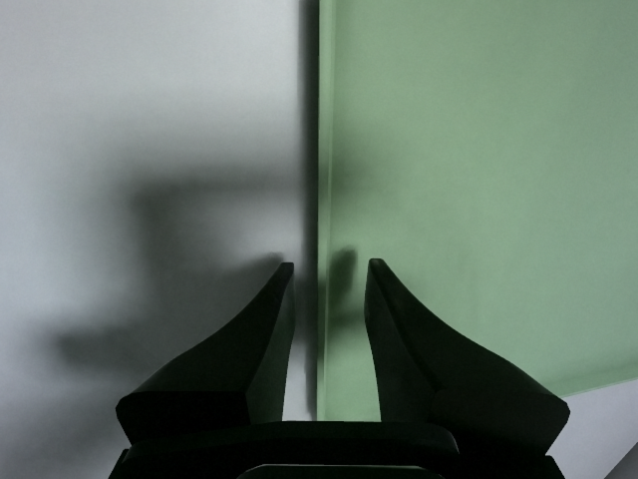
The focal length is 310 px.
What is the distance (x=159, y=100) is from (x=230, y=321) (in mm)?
72

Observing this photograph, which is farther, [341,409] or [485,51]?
[341,409]

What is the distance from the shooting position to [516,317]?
0.19m

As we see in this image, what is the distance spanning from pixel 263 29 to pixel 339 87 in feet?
0.09

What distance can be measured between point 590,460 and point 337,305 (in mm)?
427

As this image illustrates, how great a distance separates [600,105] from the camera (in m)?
0.13

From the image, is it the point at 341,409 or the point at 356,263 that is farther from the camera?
the point at 341,409

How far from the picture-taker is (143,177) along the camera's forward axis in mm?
106

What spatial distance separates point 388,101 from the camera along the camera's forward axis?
11.0 centimetres

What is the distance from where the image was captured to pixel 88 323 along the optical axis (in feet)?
0.42

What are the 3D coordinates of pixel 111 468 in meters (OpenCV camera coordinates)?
(-0.117, 0.129, 0.174)

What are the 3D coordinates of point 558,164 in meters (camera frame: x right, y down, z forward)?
(0.108, -0.034, 0.140)

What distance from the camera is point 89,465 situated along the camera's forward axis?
16.9cm

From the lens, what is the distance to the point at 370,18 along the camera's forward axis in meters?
0.10

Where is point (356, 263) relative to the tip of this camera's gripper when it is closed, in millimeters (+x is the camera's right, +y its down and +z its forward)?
(13, -4, 18)

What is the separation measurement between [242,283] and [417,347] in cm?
8.9

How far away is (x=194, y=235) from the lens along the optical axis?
120 mm

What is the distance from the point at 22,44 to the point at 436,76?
124 mm

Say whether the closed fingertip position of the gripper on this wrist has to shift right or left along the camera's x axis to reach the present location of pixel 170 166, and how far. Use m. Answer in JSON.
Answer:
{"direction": "left", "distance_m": 0.055}

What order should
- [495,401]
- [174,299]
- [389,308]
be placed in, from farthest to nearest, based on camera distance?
1. [174,299]
2. [389,308]
3. [495,401]

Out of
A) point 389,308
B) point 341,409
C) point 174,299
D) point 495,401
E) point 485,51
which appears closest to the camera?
point 495,401

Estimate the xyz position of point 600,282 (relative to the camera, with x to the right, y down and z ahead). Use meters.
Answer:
(0.173, 0.027, 0.190)

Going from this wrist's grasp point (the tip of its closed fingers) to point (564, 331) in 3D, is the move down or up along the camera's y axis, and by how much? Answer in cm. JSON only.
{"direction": "down", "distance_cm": 4.7}

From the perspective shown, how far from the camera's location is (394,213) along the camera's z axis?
0.435 ft

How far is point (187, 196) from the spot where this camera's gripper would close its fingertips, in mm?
62

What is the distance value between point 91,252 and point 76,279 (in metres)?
0.01

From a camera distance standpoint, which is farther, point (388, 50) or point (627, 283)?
point (627, 283)
